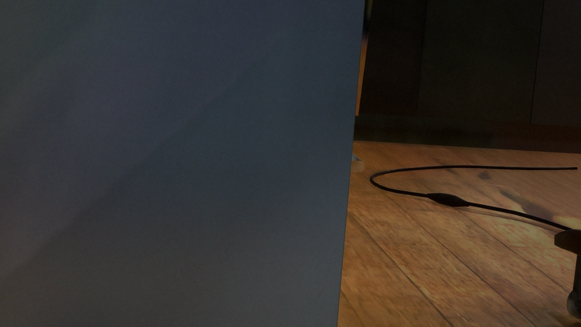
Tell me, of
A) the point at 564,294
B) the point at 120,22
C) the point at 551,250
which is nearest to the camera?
the point at 120,22

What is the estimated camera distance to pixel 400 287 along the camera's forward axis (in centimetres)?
189.1

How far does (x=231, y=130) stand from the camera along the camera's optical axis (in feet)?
3.496

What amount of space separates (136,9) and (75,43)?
6.3 cm

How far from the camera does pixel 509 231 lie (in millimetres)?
2415

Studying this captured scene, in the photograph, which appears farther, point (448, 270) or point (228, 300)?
point (448, 270)

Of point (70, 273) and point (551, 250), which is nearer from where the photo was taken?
point (70, 273)

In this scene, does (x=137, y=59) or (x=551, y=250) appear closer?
(x=137, y=59)

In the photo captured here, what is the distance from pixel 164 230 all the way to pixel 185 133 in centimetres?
9.5

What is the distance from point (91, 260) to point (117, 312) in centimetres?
5.7

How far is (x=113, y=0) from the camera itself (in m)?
1.031

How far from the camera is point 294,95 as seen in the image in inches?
42.03

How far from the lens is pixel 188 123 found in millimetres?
1059

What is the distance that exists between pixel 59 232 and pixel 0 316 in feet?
0.320

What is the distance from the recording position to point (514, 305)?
6.019 feet

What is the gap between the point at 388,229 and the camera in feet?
7.700

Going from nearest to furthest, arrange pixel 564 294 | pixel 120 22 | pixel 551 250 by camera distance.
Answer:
pixel 120 22 → pixel 564 294 → pixel 551 250

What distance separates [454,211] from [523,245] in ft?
1.074

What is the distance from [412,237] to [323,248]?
1.208 m

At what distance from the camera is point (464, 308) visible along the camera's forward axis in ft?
5.888

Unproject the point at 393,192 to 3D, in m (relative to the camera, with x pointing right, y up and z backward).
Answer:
(0.252, -0.072, -2.775)

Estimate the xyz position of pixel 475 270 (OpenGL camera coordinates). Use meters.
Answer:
(0.334, -0.194, -2.045)

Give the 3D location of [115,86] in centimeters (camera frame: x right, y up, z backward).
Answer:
(-16.2, 7.1, -104.4)
